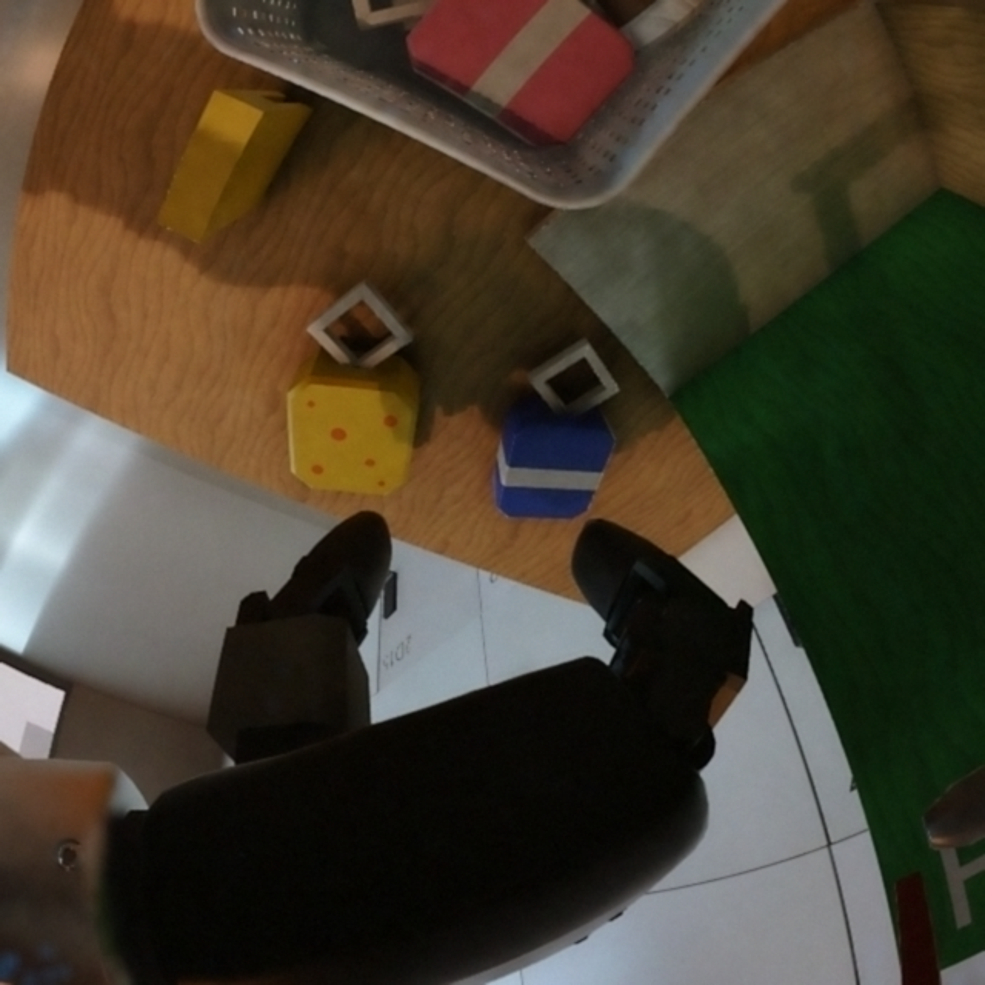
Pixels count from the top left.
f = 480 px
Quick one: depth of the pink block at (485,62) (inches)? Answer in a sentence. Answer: In this image, the depth of the pink block at (485,62) is roughly 3.4 inches.
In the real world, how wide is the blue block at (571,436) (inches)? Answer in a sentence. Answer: The physical width of the blue block at (571,436) comes out to 1.8 inches.
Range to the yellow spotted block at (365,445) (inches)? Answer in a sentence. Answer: The yellow spotted block at (365,445) is at a depth of 6.7 inches.
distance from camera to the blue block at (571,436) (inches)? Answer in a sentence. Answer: The blue block at (571,436) is at a depth of 7.1 inches.
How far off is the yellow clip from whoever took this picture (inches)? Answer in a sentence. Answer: The picture puts the yellow clip at a depth of 3.2 inches.
